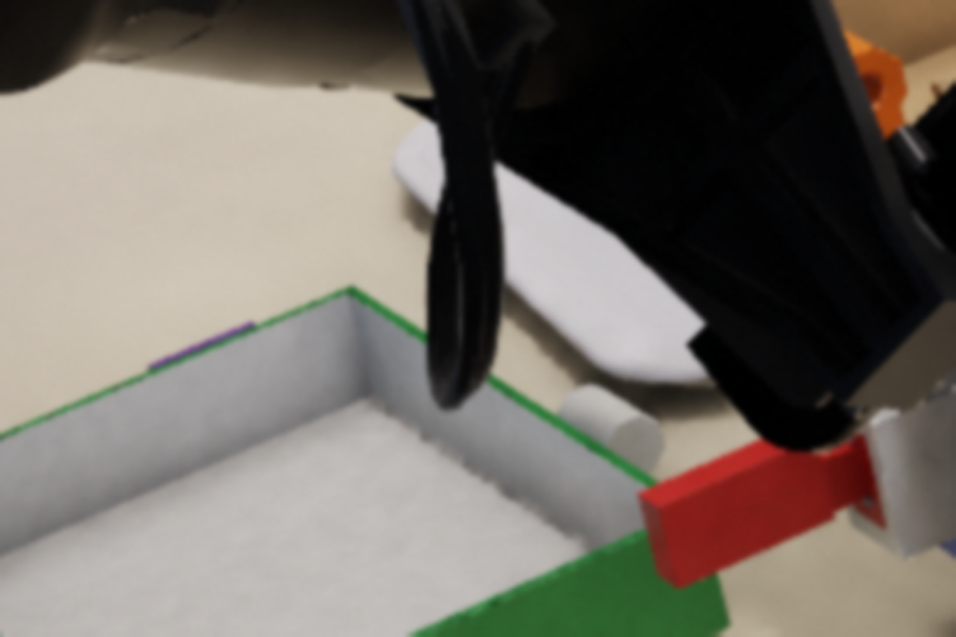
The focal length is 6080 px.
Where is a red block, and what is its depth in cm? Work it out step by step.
Location: (691, 547)
Opposite edges: (651, 544), (861, 451)
Apparent size = sqrt((861 - 651)**2 + (544 - 451)**2) = 230 px
Physical size ~ 4.5 cm
Depth = focal length * physical size / apparent size = 6080 * 4.5 / 230 = 119.0 cm
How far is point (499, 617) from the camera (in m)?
1.20
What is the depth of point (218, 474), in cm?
134.7
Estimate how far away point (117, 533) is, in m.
1.33
